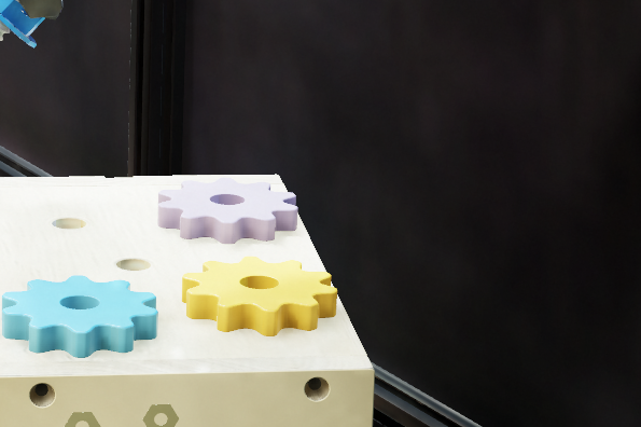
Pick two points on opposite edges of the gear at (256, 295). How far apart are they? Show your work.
True size ≈ 5.4 cm
Edges: (182, 288), (337, 304)
Apparent size = √((337 - 182)² + (304 - 288)²) = 156 px
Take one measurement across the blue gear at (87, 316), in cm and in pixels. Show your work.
True size ≈ 5.2 cm
Edges: (1, 316), (158, 316)
Apparent size = 158 - 1 = 157 px
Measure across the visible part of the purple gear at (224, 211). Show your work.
True size ≈ 5.2 cm
Edges: (157, 211), (297, 211)
Apparent size = 297 - 157 = 140 px
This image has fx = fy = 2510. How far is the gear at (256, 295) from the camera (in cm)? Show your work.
Distance from the camera = focal length × true size / apparent size = 2510 × 5.4 / 156 = 86.9 cm
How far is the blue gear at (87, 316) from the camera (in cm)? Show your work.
Distance from the camera = focal length × true size / apparent size = 2510 × 5.2 / 157 = 83.1 cm
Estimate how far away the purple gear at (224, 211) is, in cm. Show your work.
Distance from the camera = focal length × true size / apparent size = 2510 × 5.2 / 140 = 93.2 cm
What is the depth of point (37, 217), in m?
0.95
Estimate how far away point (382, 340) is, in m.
1.12
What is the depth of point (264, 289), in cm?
85.6
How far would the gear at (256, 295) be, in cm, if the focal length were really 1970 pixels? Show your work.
Distance from the camera = focal length × true size / apparent size = 1970 × 5.4 / 156 = 68.2 cm
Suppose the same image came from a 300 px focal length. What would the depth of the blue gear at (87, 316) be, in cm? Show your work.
Distance from the camera = focal length × true size / apparent size = 300 × 5.2 / 157 = 9.9 cm
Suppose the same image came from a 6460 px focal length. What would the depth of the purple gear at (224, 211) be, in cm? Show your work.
Distance from the camera = focal length × true size / apparent size = 6460 × 5.2 / 140 = 239.9 cm
